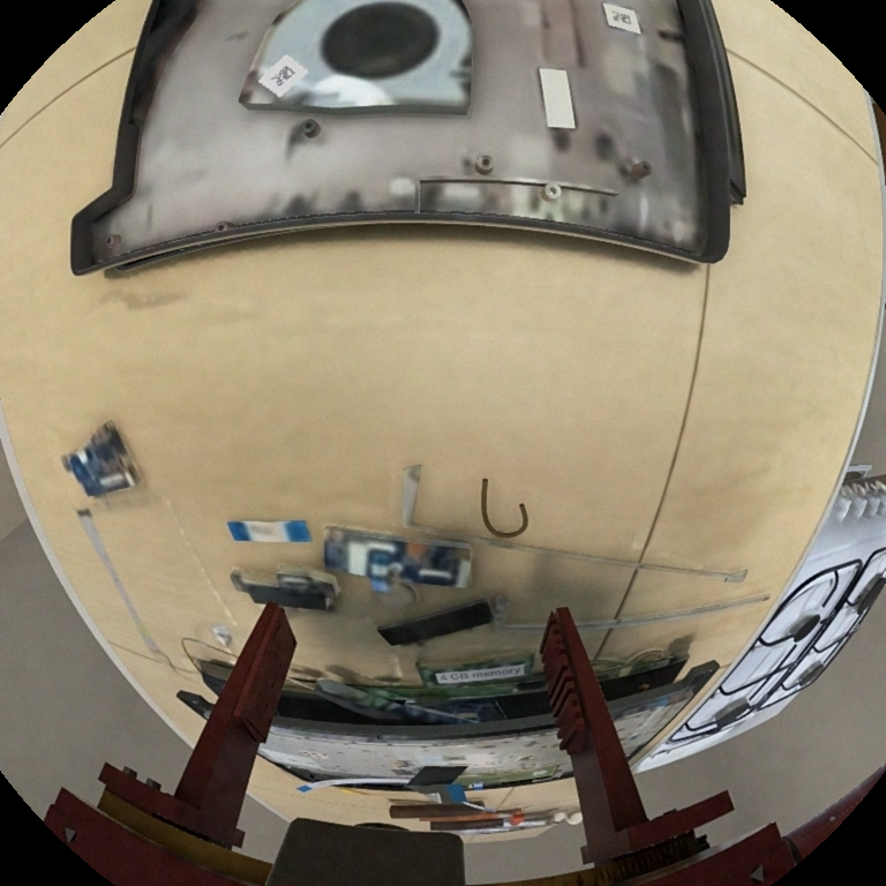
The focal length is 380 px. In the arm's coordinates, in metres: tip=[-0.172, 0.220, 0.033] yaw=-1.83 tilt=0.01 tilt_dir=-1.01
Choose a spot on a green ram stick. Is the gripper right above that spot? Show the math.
Green ram stick: at (517, 659)
Spot straight below the gripper: (420, 554)
Offset right in the image ≈ 0.052 m
Offset up in the image ≈ -0.082 m
Image right, in the arm's axes = (cos(yaw), sin(yaw)) = (cos(-1.83), sin(-1.83)) = (-0.256, -0.967)
Image up, in the arm's axes = (-sin(yaw), cos(yaw)) = (0.967, -0.256)
Move = offset right · image right + offset up · image up = 0.052 · (-0.256, -0.967) + (-0.082) · (0.967, -0.256) = (-0.093, -0.029) m
New position = tip + move = (-0.172, 0.220) + (-0.093, -0.029) = (-0.265, 0.191) m
Distance to move = √((-0.093)² + (-0.029)²) = 0.097 m
Lined up (within 0.02 m)? 0.097 ≥ 0.02, so no
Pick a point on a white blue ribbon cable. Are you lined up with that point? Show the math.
White blue ribbon cable: at (273, 530)
Spot straight below the gripper: (420, 554)
Offset right in the image ≈ -0.064 m
Offset up in the image ≈ 0.009 m
Image right, in the arm's axes = (cos(yaw), sin(yaw)) = (cos(-1.83), sin(-1.83)) = (-0.256, -0.967)
Image up, in the arm's axes = (-sin(yaw), cos(yaw)) = (0.967, -0.256)
Move = offset right · image right + offset up · image up = -0.064 · (-0.256, -0.967) + 0.009 · (0.967, -0.256) = (0.025, 0.060) m
New position = tip + move = (-0.172, 0.220) + (0.025, 0.060) = (-0.147, 0.280) m
Distance to move = √(0.025² + 0.060²) = 0.065 m
Lined up (within 0.02 m)? 0.065 ≥ 0.02, so no
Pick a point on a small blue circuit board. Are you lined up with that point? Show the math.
Small blue circuit board: at (113, 463)
Spot straight below the gripper: (420, 554)
Offset right in the image ≈ -0.151 m
Offset up in the image ≈ 0.042 m
Image right, in the arm's axes = (cos(yaw), sin(yaw)) = (cos(-1.83), sin(-1.83)) = (-0.256, -0.967)
Image up, in the arm's axes = (-sin(yaw), cos(yaw)) = (0.967, -0.256)
Move = offset right · image right + offset up · image up = -0.151 · (-0.256, -0.967) + 0.042 · (0.967, -0.256) = (0.079, 0.135) m
New position = tip + move = (-0.172, 0.220) + (0.079, 0.135) = (-0.093, 0.355) m
Distance to move = √(0.079² + 0.135²) = 0.156 m
Lined up (within 0.02 m)? 0.156 ≥ 0.02, so no
